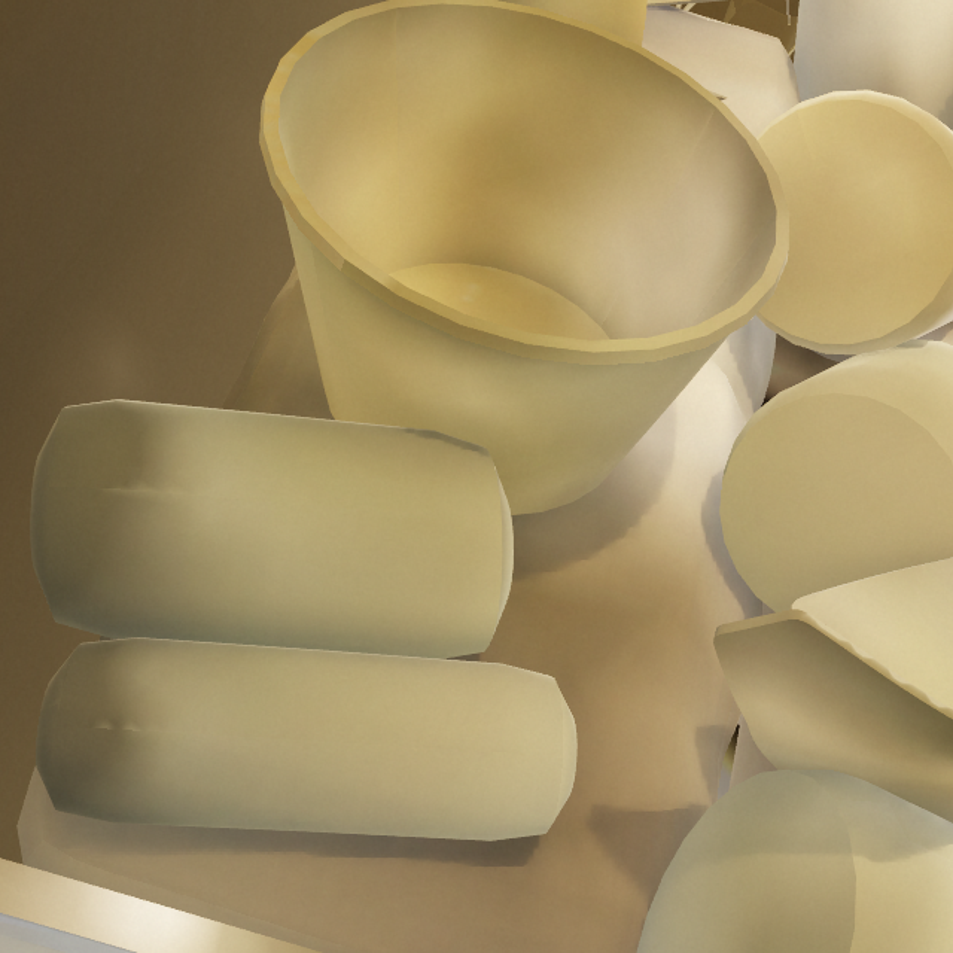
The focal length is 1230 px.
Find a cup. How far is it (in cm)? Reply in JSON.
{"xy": [445, 236], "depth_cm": 23.1}
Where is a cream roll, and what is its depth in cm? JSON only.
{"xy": [169, 718], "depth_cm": 15.2}
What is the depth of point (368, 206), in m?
0.22
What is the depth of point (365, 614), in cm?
16.7
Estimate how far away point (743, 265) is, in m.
0.19
